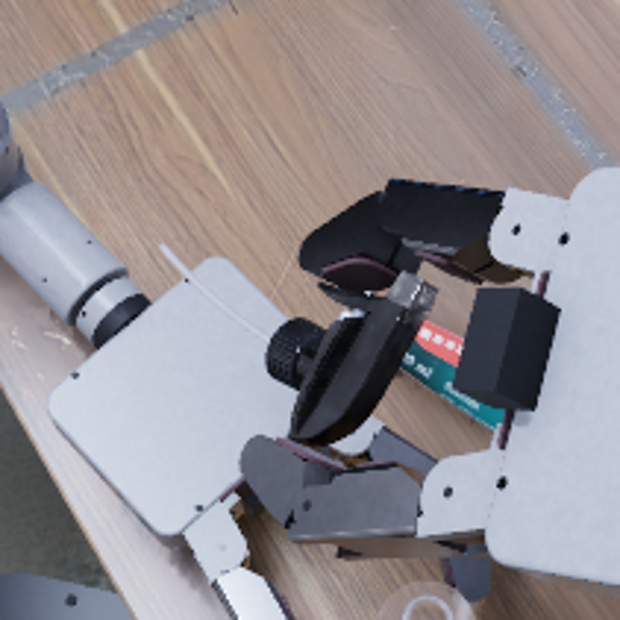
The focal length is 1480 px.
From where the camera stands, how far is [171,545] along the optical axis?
0.924m

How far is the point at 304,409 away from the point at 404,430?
1.286ft

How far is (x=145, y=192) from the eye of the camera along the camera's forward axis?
1.121m

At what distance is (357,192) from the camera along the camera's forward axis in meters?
1.117

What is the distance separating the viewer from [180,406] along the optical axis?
0.931 m

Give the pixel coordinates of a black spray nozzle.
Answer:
(324,406)

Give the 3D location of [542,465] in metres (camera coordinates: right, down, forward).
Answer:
(0.083, 0.056, 0.530)

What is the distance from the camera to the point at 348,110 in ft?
3.748

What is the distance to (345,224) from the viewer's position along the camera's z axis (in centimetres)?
67.4

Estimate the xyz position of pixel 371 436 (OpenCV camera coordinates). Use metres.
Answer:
(0.038, 0.079, 0.923)

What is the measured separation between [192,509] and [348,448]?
103 mm

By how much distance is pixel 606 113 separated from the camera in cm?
113.7

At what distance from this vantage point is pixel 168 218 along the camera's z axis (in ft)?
3.649
